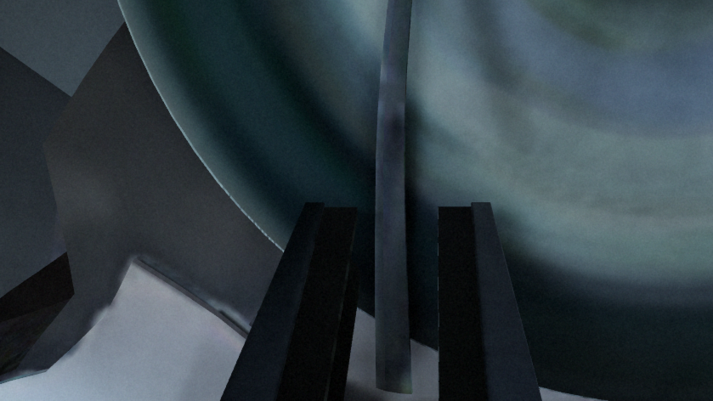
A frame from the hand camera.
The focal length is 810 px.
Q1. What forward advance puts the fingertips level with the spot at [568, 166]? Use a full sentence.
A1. The forward distance from the fingertips along the approach axis to the spot at [568, 166] is 2.9 cm.

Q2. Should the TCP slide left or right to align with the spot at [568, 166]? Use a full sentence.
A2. For alignment with the spot at [568, 166], the direction of travel is right.

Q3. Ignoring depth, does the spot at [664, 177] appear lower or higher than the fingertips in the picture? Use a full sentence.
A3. The spot at [664, 177] is higher in the picture.

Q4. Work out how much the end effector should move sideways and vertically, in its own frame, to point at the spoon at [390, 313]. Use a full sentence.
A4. In the tool frame, pointing the fingers straight at the spoon at [390, 313] calls for a shift of 0.3 cm to the left and 2.9 cm down.

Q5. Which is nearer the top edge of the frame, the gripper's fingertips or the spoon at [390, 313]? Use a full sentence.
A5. The gripper's fingertips are nearer the top of the frame than the spoon at [390, 313].

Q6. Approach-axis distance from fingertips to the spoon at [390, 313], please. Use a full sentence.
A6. Measured along the approach axis, the fingertips are short of the spoon at [390, 313] by 1.4 cm.

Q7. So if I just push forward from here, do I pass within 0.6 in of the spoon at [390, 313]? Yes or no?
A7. no

